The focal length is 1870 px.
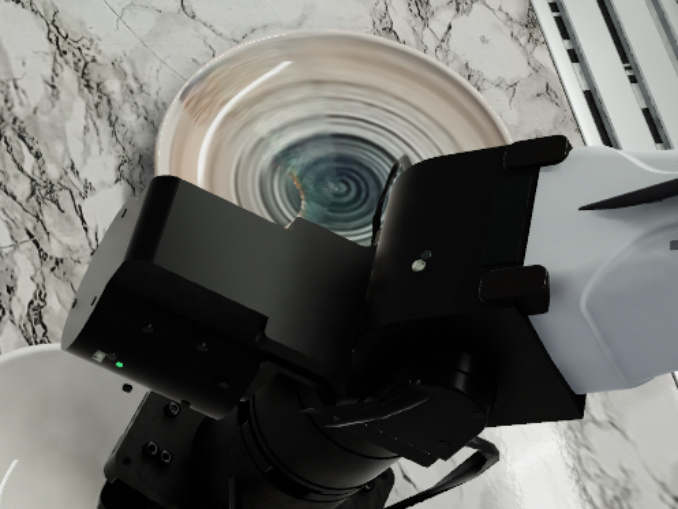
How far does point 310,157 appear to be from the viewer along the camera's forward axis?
99.1 cm

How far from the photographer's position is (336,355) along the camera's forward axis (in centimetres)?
60.1

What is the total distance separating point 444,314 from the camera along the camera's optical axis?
1.808ft

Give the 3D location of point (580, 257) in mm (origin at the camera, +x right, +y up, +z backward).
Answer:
(70, -1, -543)

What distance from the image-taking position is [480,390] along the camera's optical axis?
561mm

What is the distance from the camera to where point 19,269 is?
0.93 m

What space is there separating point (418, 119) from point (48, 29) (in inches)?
8.28

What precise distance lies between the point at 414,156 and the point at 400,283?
1.438 feet

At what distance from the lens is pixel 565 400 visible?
57.3 centimetres

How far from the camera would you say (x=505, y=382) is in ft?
1.88

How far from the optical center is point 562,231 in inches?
21.74

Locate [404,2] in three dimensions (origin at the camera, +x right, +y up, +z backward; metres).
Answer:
(0.038, 0.146, -1.078)

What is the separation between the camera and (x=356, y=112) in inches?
39.89

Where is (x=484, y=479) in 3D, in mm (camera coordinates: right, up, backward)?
(70, -107, -903)

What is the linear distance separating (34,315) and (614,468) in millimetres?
293

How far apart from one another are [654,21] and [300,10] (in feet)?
0.70
